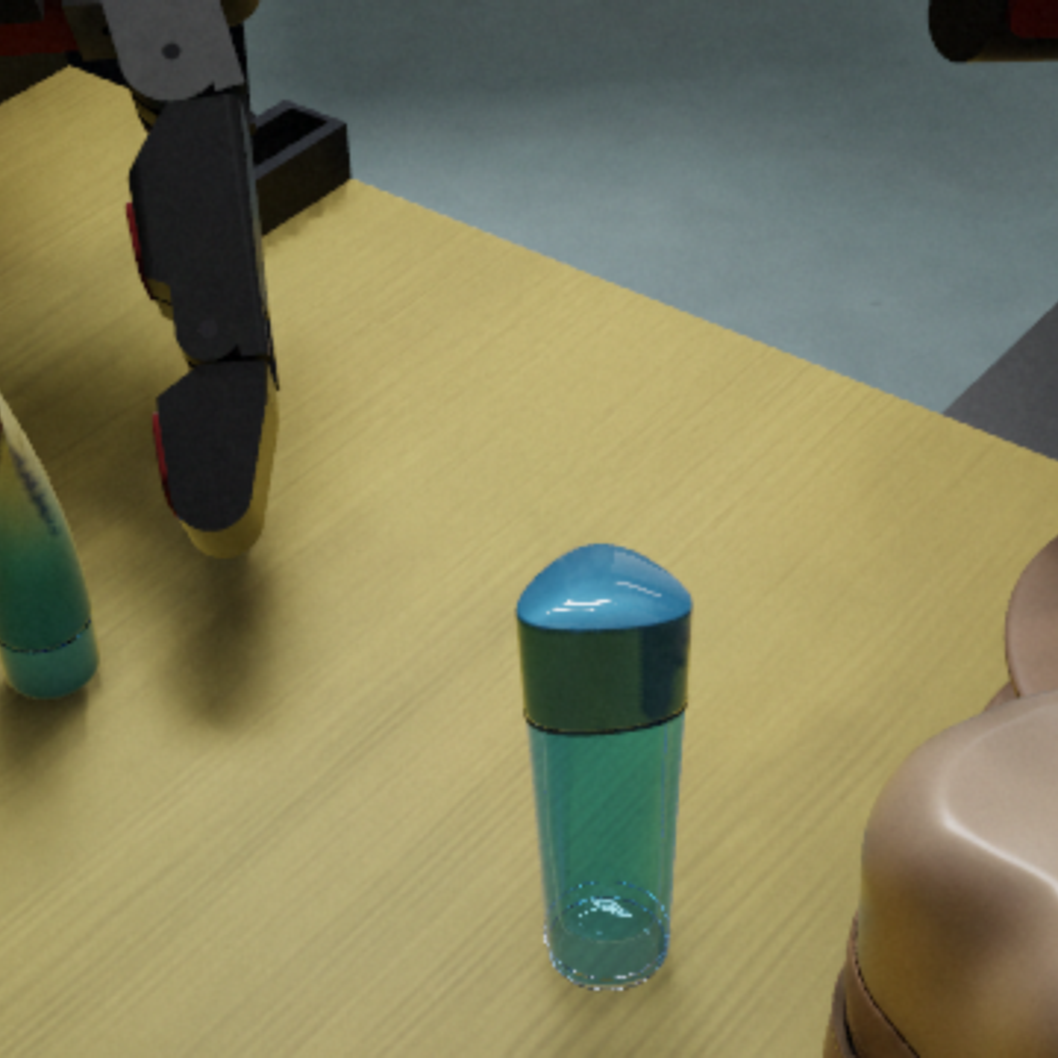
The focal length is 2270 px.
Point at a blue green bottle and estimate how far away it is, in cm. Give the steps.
Location: (601, 938)
Edges: (537, 852), (675, 845)
Apparent span = sqrt((675 - 537)^2 + (852 - 845)^2) = 138 px
Physical span: about 3.6 cm
Depth = focal length * physical span / apparent span = 2270 * 3.6 / 138 = 59.2 cm
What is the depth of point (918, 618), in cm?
73.7
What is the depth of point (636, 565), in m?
0.556
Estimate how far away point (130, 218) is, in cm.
72.1
